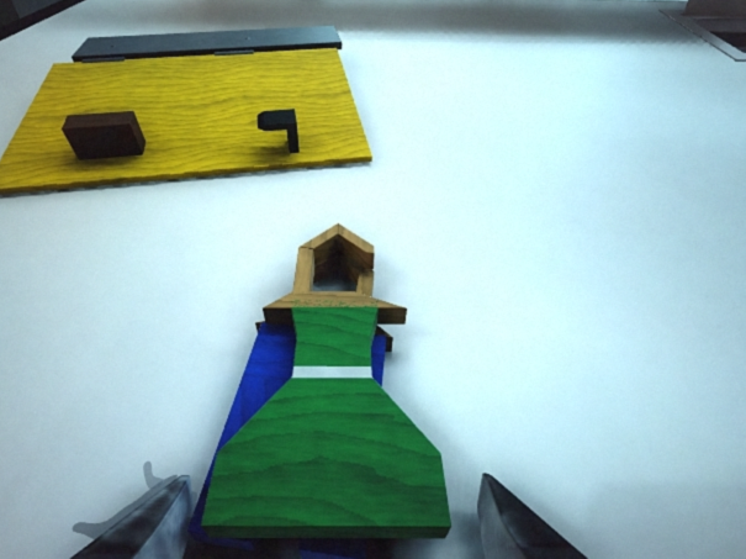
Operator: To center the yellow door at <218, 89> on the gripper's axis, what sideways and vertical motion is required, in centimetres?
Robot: Left 6.5 cm, up 9.9 cm.
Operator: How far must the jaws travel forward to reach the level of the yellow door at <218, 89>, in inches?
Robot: 6.4 in.
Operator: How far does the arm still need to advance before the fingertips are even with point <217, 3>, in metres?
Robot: 0.354 m.
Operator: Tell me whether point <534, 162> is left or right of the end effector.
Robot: Right.
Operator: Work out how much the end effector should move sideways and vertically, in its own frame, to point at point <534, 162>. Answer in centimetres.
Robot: Right 8.4 cm, up 6.4 cm.
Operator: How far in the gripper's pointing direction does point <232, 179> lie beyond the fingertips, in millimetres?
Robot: 111 mm.
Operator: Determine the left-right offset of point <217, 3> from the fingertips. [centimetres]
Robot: Left 11.5 cm.
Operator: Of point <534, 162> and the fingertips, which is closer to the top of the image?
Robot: Point <534, 162>.
